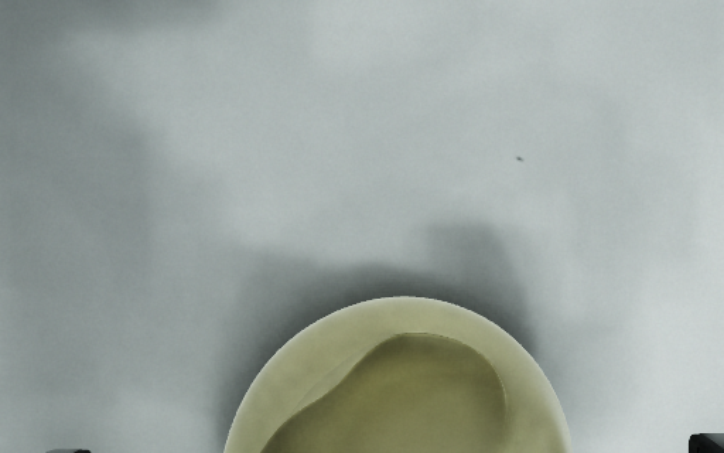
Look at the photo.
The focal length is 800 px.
- Tell me the along-axis distance from the gripper's tips to the spot at pixel (525,198). I need it in cm. Format: JSON
- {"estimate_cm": 4.7}
- Gripper pointing at the spot at pixel (713,79) with under 4 cm of offset from its axis? Format: JSON
- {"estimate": false}
- How far forward must the end effector still travel before its fingertips come level with the spot at pixel (713,79)? I need it in cm. Format: JSON
- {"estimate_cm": 5.4}
